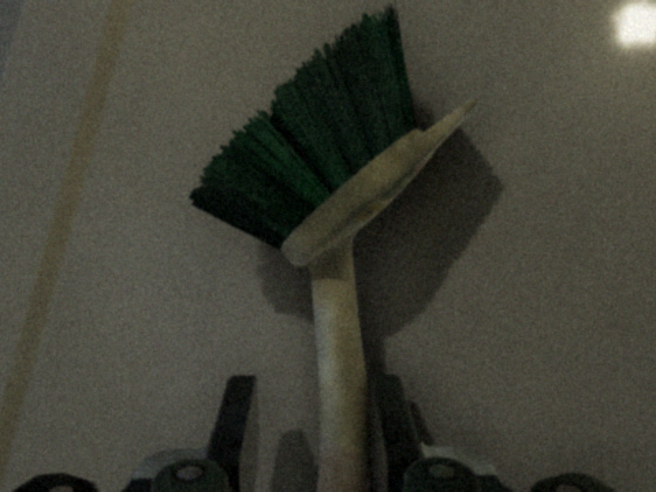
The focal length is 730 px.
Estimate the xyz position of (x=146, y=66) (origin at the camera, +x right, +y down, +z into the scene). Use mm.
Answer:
(-55, -54, 218)

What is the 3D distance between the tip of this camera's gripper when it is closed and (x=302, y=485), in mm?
24

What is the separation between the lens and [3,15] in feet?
1.265

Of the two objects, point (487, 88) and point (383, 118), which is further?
point (487, 88)

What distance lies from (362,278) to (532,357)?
0.044 metres

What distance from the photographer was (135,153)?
21.5 cm

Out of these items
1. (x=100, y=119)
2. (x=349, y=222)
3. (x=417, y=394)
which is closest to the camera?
(x=349, y=222)

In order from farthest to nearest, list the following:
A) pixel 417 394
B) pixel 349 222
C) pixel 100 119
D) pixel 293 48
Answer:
pixel 100 119 > pixel 293 48 > pixel 417 394 > pixel 349 222

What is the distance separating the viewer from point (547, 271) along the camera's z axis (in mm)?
159

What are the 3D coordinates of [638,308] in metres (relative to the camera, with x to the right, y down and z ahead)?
(0.064, 0.013, 0.150)

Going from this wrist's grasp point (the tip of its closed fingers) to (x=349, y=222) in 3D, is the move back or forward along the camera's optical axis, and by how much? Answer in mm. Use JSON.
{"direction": "back", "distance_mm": 21}

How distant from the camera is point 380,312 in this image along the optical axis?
17.4cm

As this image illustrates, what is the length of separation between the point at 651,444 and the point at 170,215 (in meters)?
0.134

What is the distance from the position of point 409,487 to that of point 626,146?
0.292 feet

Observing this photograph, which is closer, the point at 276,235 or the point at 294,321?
the point at 276,235

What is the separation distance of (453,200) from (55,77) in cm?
13.8

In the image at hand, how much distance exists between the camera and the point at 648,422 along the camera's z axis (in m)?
0.146

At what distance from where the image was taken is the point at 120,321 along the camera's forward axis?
0.207 metres

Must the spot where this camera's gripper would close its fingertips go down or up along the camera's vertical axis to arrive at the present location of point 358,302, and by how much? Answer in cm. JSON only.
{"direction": "up", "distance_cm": 2.5}

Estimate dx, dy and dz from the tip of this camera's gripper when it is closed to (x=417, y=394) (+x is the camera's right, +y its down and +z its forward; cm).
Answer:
(2.3, -0.4, 0.5)

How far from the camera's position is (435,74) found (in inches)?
6.97

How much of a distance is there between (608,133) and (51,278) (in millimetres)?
162

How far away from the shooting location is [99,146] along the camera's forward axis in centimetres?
22.2

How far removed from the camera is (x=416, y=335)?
6.68 inches

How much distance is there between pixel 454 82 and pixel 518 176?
0.094 feet

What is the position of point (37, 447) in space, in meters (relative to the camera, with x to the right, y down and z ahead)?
(-0.086, 0.060, 0.214)

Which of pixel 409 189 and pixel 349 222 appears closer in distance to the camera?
pixel 349 222
